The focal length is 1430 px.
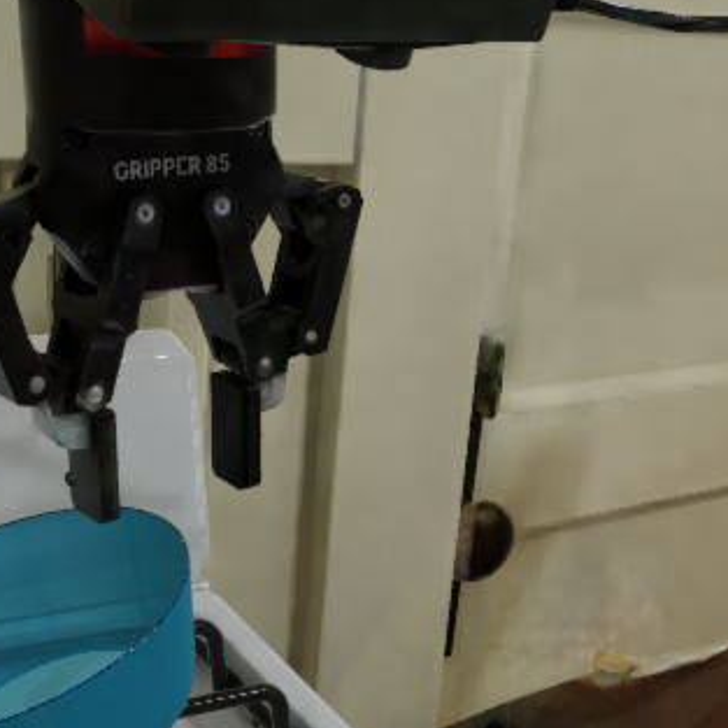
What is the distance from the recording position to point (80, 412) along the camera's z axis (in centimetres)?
46.3

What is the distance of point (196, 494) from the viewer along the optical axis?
66.2 cm

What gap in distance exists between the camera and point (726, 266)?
108.5cm

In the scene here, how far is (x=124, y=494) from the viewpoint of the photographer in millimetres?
647

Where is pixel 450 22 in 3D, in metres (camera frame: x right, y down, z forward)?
(0.024, -0.093, 0.391)

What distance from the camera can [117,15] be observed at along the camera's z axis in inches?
13.28

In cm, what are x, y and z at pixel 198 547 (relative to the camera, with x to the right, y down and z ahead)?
(-7.3, 8.3, 66.0)

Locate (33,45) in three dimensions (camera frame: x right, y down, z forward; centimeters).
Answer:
(-9.3, -9.1, 42.7)

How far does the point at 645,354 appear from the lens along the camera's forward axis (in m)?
1.068

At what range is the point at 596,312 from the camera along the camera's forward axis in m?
1.030

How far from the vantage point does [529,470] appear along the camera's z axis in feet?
3.381

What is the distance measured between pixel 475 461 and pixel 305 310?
20.64 inches

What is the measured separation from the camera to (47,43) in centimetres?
42.1

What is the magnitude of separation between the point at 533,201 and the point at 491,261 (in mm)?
54
